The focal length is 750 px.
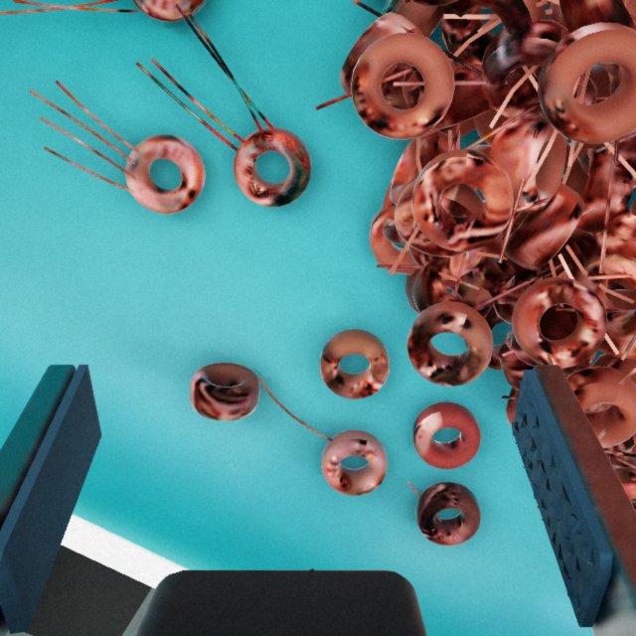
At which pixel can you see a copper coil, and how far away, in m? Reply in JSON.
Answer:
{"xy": [254, 146], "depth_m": 0.251}

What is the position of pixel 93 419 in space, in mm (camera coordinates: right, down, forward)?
(-50, 23, 169)

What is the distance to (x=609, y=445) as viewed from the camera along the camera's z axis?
0.783 ft

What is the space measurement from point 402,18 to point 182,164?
88 millimetres

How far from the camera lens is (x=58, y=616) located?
36.27 inches

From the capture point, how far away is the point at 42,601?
0.912 meters

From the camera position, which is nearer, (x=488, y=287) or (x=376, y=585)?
(x=376, y=585)

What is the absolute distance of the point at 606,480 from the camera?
134 millimetres

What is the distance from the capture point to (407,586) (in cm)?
6.6

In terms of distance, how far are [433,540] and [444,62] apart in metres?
0.202

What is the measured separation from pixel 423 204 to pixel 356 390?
0.349 ft

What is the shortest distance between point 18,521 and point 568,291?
158 mm

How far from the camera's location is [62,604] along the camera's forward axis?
913 mm

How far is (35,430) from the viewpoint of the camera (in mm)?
146

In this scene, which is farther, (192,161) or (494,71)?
(192,161)

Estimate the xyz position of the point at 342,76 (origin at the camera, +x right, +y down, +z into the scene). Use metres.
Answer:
(0.007, -0.069, 0.214)

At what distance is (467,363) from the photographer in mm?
236

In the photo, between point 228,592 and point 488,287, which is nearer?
point 228,592
